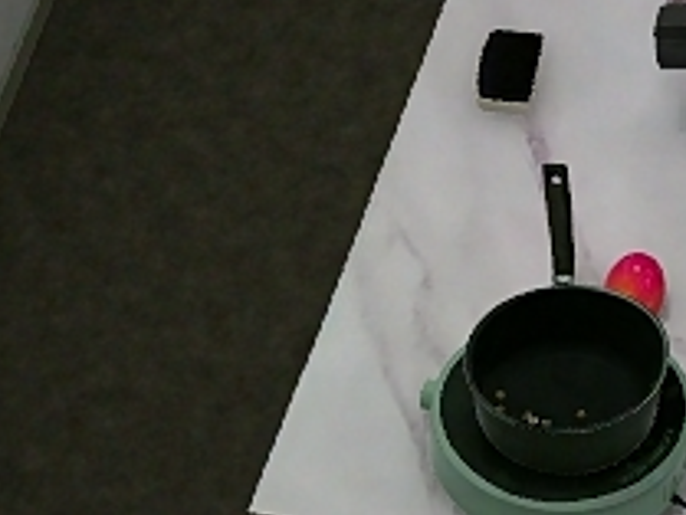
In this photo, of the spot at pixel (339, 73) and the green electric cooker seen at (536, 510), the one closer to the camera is the green electric cooker seen at (536, 510).
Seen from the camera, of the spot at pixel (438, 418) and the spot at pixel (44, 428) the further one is the spot at pixel (44, 428).
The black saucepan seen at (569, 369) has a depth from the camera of 454 cm.
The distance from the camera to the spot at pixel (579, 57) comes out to 495 cm.
